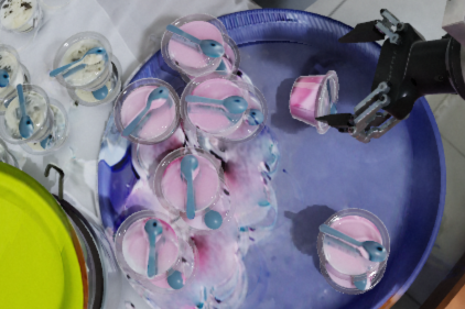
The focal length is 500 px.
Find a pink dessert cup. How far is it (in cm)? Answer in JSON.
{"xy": [310, 91], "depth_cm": 58.2}
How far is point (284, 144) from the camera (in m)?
0.64
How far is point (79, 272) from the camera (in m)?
0.44
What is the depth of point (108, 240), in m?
0.60
